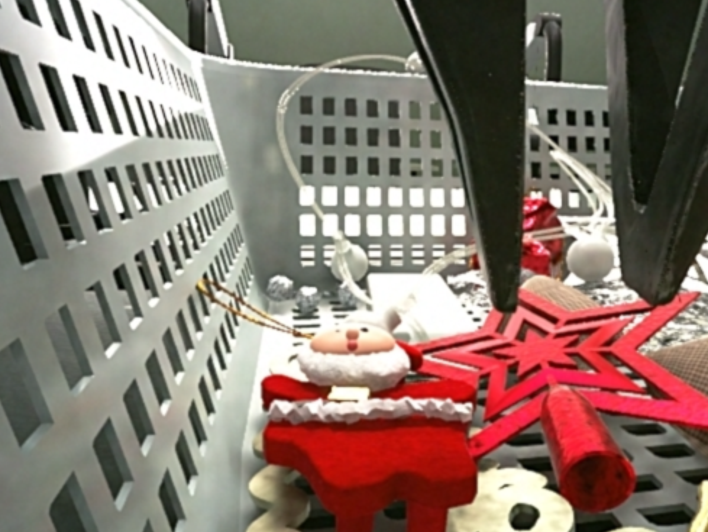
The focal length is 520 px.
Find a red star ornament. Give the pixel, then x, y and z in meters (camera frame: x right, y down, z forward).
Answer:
[590,474], at (0.045, 0.040, 0.098)

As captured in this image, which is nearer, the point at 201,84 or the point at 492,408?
the point at 492,408

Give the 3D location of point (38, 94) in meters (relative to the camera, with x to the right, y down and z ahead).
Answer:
(-0.038, -0.021, 0.066)

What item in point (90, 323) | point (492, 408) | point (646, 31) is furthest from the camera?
point (492, 408)

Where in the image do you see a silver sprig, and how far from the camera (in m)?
(284, 286), 0.214 m

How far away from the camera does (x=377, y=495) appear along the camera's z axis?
7.8cm

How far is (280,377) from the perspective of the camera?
0.387ft

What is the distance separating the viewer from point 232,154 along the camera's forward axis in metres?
0.226

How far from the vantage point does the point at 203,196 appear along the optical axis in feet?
0.515

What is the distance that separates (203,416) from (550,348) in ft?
0.274

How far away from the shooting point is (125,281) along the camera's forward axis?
3.21 inches

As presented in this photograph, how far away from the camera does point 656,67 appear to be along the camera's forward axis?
8.5 cm

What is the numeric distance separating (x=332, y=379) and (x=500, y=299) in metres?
0.043

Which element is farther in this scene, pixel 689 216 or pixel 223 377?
pixel 223 377

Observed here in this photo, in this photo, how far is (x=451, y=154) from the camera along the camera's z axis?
252mm

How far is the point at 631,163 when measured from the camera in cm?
8.5

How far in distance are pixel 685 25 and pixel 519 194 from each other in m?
0.050

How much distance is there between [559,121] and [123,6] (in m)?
0.211

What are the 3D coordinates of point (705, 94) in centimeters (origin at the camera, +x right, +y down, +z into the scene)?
(4.4, -2.1, 6.2)

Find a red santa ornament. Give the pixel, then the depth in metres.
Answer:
[343, 445], 0.088 metres

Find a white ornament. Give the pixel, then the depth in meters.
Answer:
(400,308), 0.148 meters
